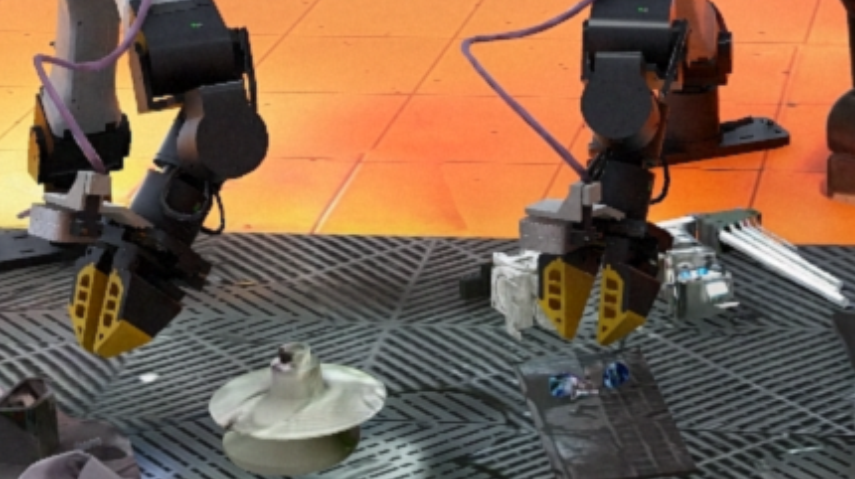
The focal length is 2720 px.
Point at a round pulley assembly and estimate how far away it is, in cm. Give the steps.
Location: (303, 432)
Endpoints: (230, 458), (362, 369)
Apparent size = sqrt((362 - 230)**2 + (458 - 369)**2) = 159 px
Actual size ~ 12.4 cm
Distance = focal length * actual size / apparent size = 2720 * 12.4 / 159 = 212.1 cm
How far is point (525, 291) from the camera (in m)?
2.33
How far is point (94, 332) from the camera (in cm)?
208.1
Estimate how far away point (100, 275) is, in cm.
208.0
